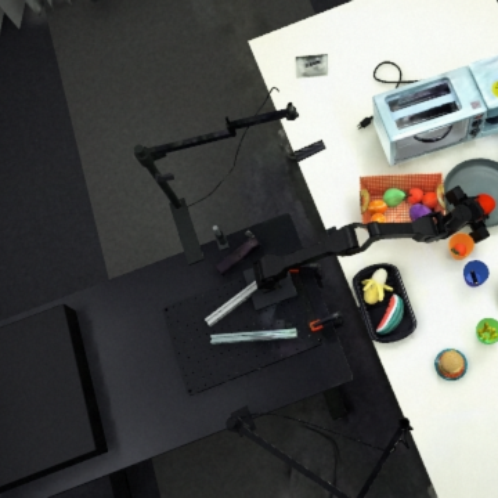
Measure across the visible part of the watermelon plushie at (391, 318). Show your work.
Actual size ≈ 12.6 cm
Opposite edges: (384, 334), (401, 297)
Size in pixels = sqrt((401 - 384)^2 + (334 - 297)^2) = 41 px
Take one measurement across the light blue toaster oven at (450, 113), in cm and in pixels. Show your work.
Actual size ≈ 24.1 cm
Opposite edges: (437, 74), (460, 143)
Size in pixels = sqrt((460 - 437)^2 + (143 - 74)^2) = 73 px
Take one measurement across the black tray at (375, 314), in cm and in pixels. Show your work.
Actual size ≈ 25.7 cm
Opposite edges: (371, 265), (397, 341)
Size in pixels = sqrt((397 - 371)^2 + (341 - 265)^2) = 80 px
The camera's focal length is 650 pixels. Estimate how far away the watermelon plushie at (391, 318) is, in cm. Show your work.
Distance from the camera = focal length * actual size / size in pixels = 650 * 12.6 / 41 = 199.8 cm
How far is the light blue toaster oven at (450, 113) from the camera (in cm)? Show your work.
Distance from the camera = focal length * actual size / size in pixels = 650 * 24.1 / 73 = 214.6 cm
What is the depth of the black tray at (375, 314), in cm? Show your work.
Distance from the camera = focal length * actual size / size in pixels = 650 * 25.7 / 80 = 208.8 cm
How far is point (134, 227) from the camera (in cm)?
313.0
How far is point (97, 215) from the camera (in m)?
3.176
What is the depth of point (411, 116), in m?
2.227
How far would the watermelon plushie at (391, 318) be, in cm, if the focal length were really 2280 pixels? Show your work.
Distance from the camera = focal length * actual size / size in pixels = 2280 * 12.6 / 41 = 700.7 cm
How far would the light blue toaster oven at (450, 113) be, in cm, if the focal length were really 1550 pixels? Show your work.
Distance from the camera = focal length * actual size / size in pixels = 1550 * 24.1 / 73 = 511.7 cm
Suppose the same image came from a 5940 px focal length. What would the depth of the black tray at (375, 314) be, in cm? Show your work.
Distance from the camera = focal length * actual size / size in pixels = 5940 * 25.7 / 80 = 1908.2 cm
